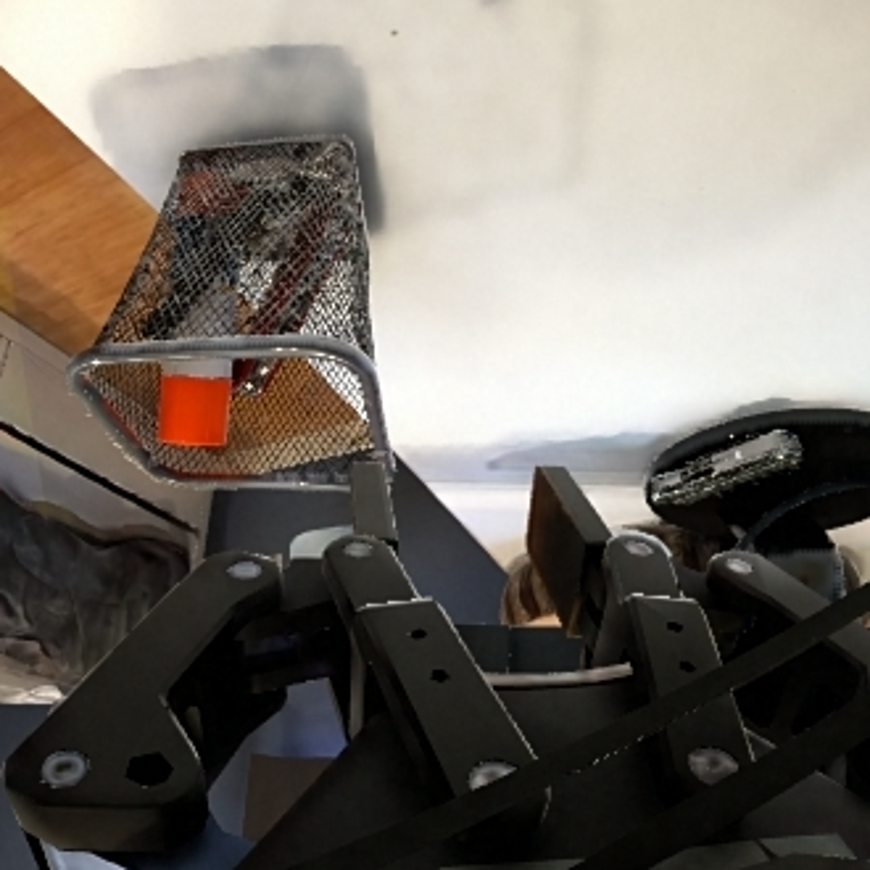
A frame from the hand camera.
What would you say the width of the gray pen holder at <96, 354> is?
around 0.086 m
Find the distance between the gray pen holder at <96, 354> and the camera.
around 0.214 m
